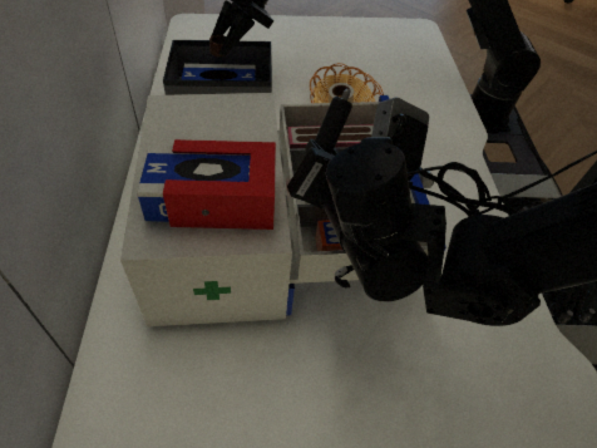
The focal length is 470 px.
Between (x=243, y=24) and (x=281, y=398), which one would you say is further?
(x=243, y=24)

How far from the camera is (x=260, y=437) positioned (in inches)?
19.41

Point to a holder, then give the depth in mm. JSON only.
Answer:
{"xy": [257, 213], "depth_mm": 455}

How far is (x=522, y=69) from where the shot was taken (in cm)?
82.0

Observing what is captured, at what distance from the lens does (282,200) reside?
0.501 meters

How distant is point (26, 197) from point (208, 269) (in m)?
0.180

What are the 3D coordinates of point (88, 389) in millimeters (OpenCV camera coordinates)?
(-231, 180, 507)

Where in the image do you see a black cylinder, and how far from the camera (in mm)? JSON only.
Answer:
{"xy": [326, 129], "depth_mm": 509}

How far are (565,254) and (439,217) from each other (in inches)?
3.31

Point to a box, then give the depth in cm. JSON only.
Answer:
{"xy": [233, 165], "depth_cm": 46.3}

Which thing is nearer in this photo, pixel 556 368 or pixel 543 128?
pixel 556 368

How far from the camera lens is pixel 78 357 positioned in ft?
1.732

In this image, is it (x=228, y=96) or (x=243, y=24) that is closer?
(x=228, y=96)

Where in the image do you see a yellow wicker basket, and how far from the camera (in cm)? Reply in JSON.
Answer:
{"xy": [319, 85], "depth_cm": 81.9}

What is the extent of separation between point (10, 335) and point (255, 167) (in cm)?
26.2

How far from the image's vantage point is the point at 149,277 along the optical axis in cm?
46.9

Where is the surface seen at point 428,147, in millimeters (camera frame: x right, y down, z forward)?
(216, -130, 788)

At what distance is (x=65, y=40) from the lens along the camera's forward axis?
477mm

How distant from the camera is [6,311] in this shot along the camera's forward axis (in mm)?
384

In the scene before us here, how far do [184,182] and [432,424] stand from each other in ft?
1.191

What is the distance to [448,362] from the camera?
55.9cm
